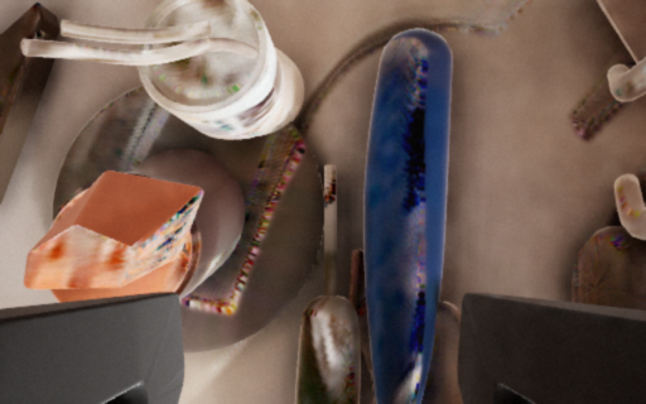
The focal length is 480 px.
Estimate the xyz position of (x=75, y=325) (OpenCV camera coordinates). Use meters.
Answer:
(-0.022, 0.011, 0.042)

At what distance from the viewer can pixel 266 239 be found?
145 mm

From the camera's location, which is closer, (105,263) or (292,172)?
(105,263)

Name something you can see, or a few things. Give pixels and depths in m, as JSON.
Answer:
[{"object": "dark green handle", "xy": [322, 320], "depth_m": 0.131}, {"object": "blue handled screwdriver", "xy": [408, 102], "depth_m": 0.129}, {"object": "small whitish cylinder", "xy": [254, 81], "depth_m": 0.101}]

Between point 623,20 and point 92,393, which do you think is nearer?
point 92,393

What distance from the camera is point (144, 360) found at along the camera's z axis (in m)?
0.057

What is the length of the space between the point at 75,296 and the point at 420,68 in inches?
4.03

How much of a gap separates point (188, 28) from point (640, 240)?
115 millimetres

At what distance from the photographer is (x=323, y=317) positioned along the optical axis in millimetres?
131

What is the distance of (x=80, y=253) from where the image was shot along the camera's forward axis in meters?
0.093

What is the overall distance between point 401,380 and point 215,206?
0.212 ft

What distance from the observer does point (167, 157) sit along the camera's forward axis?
142mm

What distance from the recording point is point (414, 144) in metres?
0.126

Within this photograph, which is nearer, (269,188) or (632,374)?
(632,374)

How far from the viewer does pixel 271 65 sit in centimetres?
10.6

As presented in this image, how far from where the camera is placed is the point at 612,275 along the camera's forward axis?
12.2cm

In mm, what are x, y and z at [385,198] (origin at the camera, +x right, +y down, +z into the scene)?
(16, -1, 126)

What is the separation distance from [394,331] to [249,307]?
47mm
